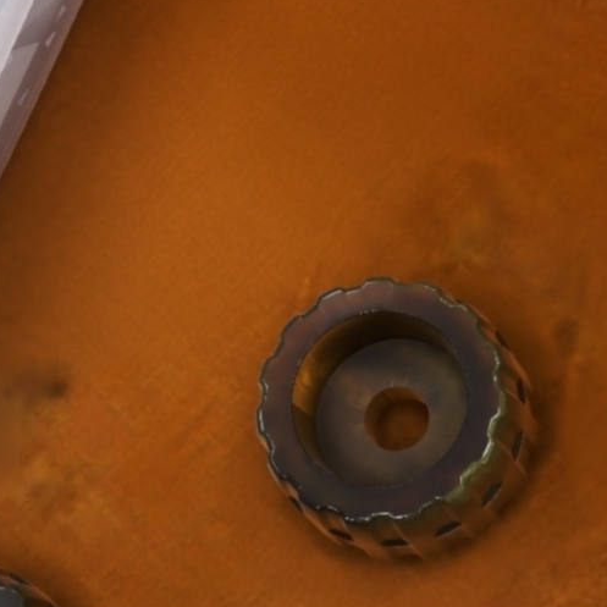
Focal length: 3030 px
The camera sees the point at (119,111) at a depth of 746 millimeters.
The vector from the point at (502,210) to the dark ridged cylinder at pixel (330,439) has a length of 70 millimeters.
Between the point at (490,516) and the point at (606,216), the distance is 78 millimeters.
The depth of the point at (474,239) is 717 millimeters.
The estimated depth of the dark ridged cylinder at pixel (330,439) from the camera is 697 millimeters.
